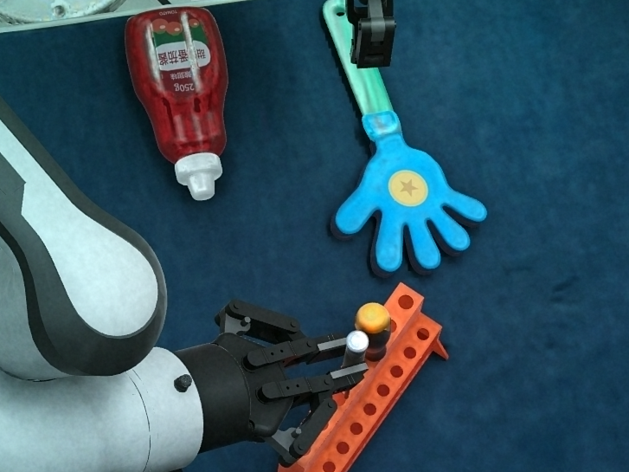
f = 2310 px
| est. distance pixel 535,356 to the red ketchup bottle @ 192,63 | 0.39 m. |
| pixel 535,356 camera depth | 2.00 m. |
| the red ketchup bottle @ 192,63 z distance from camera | 2.03 m. |
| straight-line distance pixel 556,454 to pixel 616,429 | 0.06 m. |
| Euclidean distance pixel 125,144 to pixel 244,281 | 0.17 m. |
